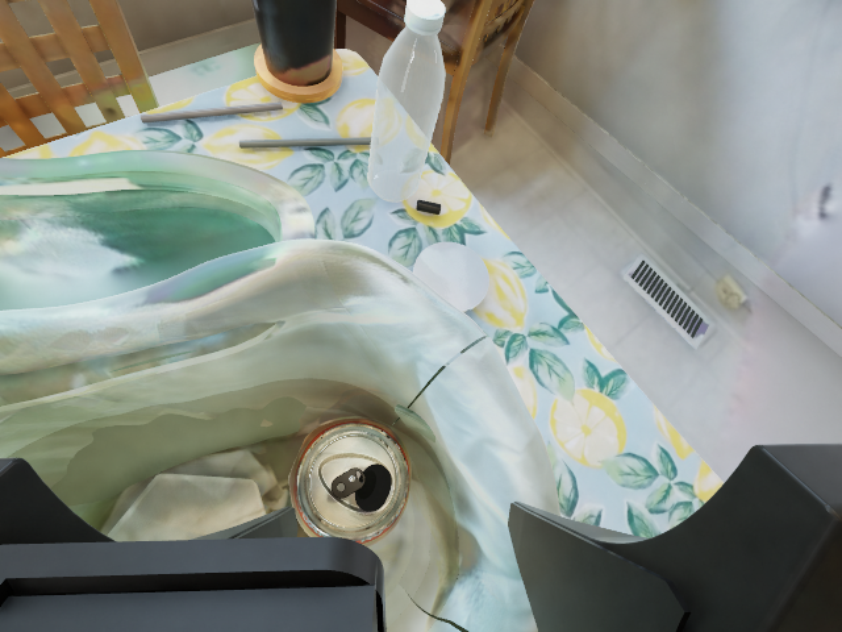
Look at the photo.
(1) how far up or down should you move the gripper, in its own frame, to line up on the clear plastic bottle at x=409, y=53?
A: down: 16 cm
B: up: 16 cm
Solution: B
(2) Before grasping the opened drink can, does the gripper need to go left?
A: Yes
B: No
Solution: A
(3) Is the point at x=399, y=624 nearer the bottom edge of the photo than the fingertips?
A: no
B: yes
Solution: B
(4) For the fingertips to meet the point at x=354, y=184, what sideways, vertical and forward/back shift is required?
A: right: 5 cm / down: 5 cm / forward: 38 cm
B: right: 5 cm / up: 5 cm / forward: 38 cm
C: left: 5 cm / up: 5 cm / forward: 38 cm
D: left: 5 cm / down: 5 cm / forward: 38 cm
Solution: C
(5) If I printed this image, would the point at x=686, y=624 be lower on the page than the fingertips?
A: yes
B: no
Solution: A
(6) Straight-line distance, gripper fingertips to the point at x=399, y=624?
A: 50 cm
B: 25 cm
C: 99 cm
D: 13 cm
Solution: D
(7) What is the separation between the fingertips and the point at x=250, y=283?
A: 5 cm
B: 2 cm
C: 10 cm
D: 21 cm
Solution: C
